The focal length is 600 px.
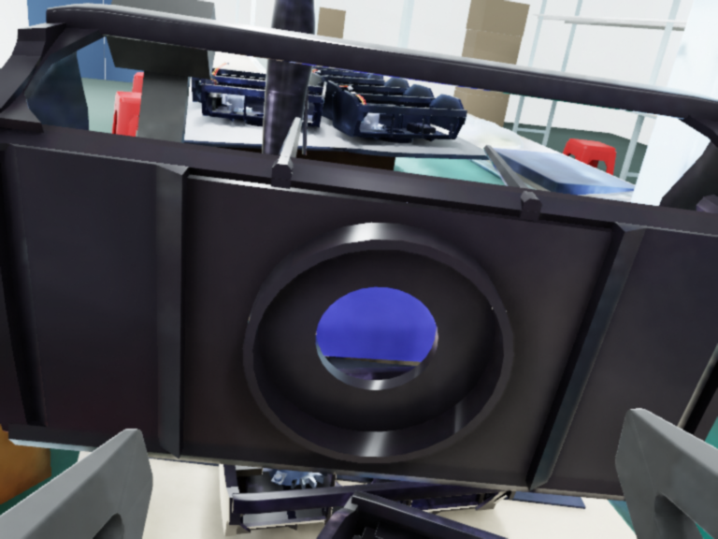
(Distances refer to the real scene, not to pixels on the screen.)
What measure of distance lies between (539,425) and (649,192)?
1.101 feet

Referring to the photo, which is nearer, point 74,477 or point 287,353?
point 74,477

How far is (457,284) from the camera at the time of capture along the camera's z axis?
0.135 metres

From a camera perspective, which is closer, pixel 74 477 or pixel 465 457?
pixel 74 477

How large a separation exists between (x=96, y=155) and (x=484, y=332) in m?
0.092

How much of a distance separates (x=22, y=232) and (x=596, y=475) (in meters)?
0.153

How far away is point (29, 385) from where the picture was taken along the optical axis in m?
0.151

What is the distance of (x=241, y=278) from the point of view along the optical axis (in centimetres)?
13.4

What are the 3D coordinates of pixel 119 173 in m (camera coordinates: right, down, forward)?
(-0.049, -0.019, 0.123)

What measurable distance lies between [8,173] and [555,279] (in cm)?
11.9

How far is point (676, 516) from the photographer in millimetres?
99

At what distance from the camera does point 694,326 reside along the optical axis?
14.1 cm

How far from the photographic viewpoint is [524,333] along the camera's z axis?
5.58 inches

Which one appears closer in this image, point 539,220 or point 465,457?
point 539,220

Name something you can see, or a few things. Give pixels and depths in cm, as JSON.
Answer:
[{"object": "black fan housing", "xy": [566, 327], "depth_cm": 14.1}]

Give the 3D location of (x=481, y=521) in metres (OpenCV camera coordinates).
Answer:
(0.084, 0.174, 0.417)

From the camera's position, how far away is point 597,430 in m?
0.156

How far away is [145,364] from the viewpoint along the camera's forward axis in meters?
0.144
